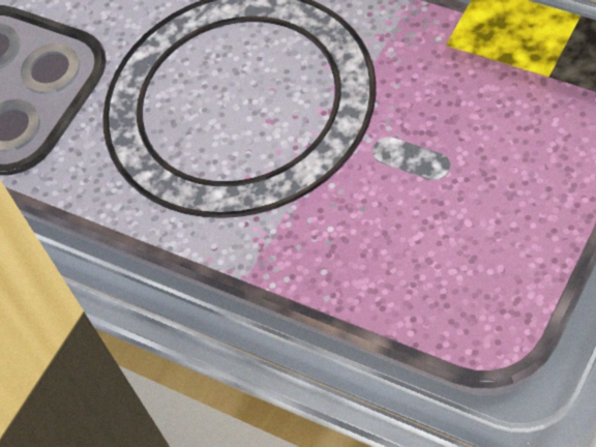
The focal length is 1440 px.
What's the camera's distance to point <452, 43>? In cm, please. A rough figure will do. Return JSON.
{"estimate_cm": 29}
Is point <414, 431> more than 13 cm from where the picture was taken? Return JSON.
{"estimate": true}
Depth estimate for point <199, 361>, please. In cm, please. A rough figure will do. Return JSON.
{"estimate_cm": 27}
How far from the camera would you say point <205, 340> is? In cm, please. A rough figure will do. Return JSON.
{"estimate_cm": 27}
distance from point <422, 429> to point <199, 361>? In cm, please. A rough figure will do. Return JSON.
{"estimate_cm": 4}
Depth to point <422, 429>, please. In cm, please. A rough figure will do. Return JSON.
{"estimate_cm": 26}
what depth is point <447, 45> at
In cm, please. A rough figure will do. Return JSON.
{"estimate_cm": 29}
